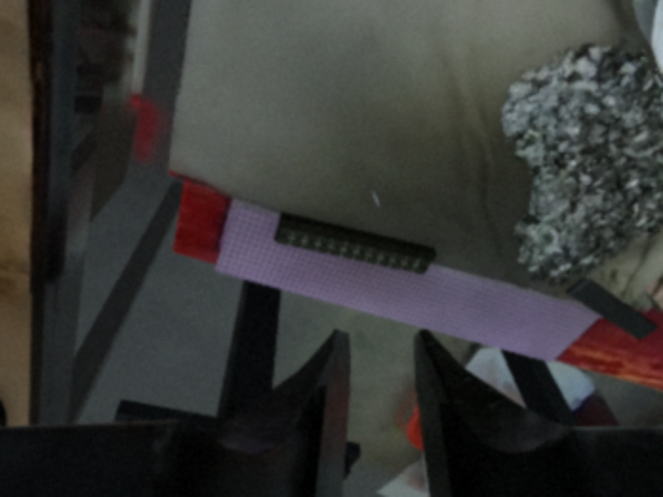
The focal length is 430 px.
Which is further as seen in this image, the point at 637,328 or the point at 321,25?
the point at 637,328

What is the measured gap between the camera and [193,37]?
0.192 meters

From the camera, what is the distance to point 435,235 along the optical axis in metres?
0.255

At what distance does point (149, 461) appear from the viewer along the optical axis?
0.103 ft

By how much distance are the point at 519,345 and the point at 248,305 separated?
0.310 metres

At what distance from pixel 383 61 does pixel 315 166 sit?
0.061m

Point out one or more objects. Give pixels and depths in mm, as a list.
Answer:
- purple checked mat (475, 313): 293 mm

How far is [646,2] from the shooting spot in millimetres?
174

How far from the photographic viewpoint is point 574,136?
8.45 inches

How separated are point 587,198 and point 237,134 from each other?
0.635 ft

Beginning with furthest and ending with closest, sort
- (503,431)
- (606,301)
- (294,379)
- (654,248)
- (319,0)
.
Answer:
1. (606,301)
2. (654,248)
3. (319,0)
4. (294,379)
5. (503,431)

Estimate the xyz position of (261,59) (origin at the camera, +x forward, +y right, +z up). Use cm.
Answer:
(19.7, -3.0, 8.4)

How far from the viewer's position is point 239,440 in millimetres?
67

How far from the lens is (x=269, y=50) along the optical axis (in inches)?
7.68

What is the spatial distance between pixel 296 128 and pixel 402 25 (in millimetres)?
67

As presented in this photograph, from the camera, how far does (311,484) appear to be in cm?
7.9

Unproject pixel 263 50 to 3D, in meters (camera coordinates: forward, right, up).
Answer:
(0.195, -0.029, 0.087)

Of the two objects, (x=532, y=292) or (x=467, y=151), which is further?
(x=532, y=292)
